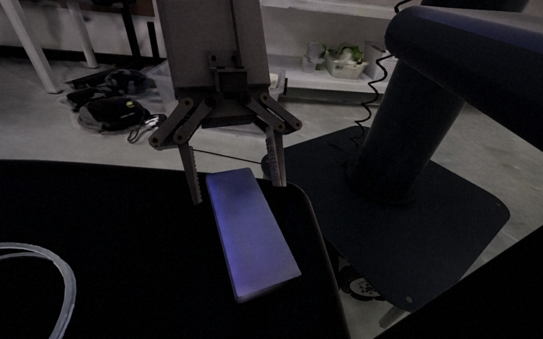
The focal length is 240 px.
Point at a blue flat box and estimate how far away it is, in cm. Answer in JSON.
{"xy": [263, 251], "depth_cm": 21.0}
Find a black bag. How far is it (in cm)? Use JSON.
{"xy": [93, 112], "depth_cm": 113.0}
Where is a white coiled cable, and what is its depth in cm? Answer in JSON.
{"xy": [54, 258], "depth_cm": 19.3}
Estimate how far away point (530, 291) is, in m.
0.089
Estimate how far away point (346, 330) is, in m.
0.192
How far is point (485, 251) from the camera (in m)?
0.832
